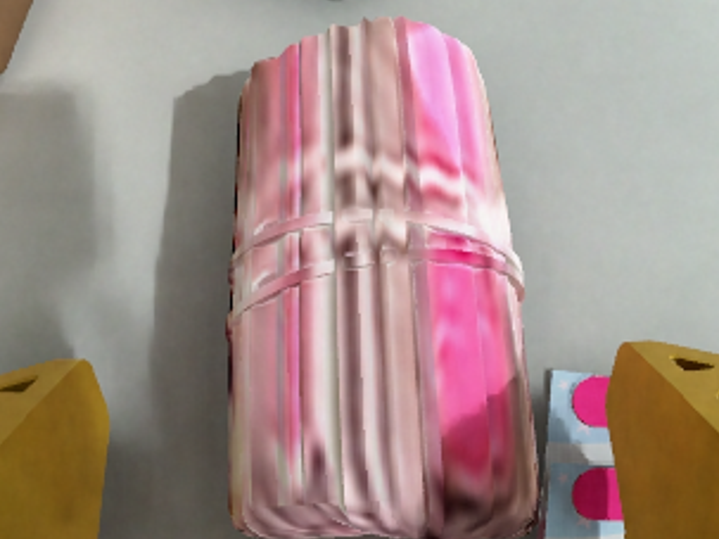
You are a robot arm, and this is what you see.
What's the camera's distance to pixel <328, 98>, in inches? Its depth is about 3.8 inches.
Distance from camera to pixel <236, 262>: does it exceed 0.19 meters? nope
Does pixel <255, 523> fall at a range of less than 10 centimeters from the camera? yep
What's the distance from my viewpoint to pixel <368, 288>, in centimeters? Roughly 8.5 centimeters from the viewpoint.
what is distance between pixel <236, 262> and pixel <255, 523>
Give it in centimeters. Estimated: 3.9 centimeters.
